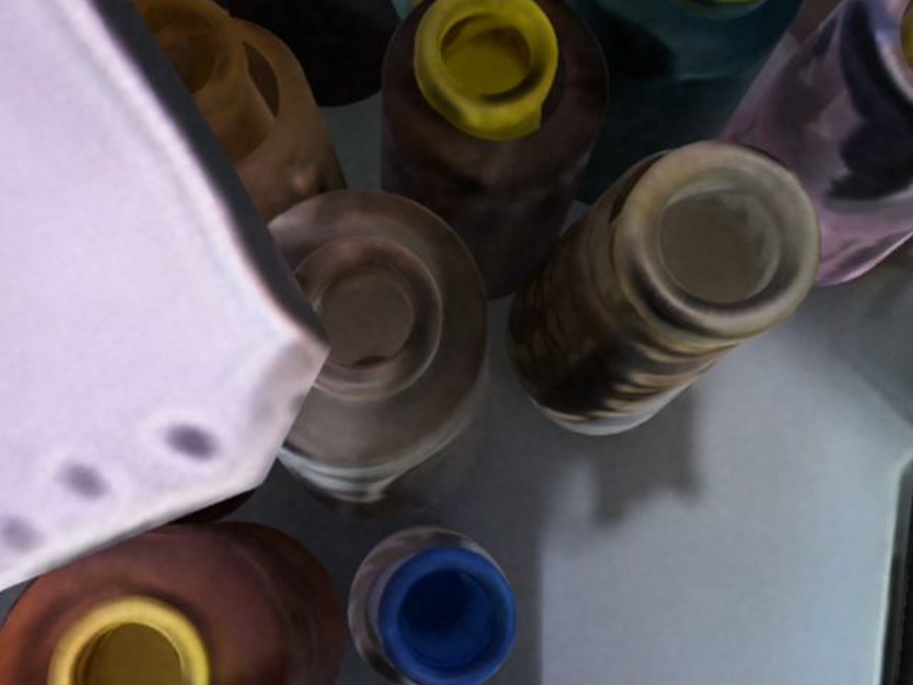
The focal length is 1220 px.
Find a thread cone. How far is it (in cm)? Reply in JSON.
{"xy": [447, 635], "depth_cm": 24.9}
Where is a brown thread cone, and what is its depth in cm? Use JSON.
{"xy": [721, 267], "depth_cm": 22.9}
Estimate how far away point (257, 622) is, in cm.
18.8
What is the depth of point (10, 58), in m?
0.156
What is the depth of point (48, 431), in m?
0.164
